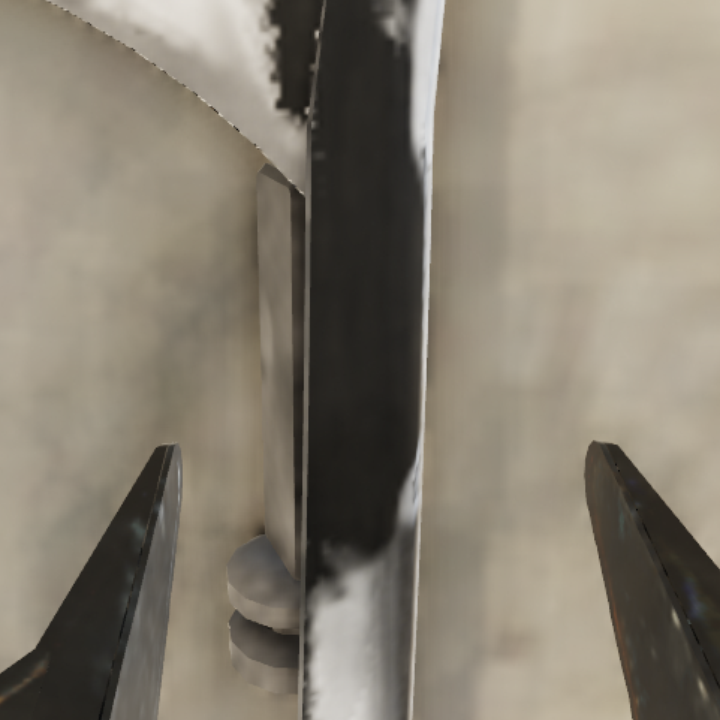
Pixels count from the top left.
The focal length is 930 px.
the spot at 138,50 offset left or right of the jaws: left by 2.3 centimeters
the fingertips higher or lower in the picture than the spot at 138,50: lower
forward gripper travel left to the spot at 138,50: 0.9 centimeters
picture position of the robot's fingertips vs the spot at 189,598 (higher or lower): higher
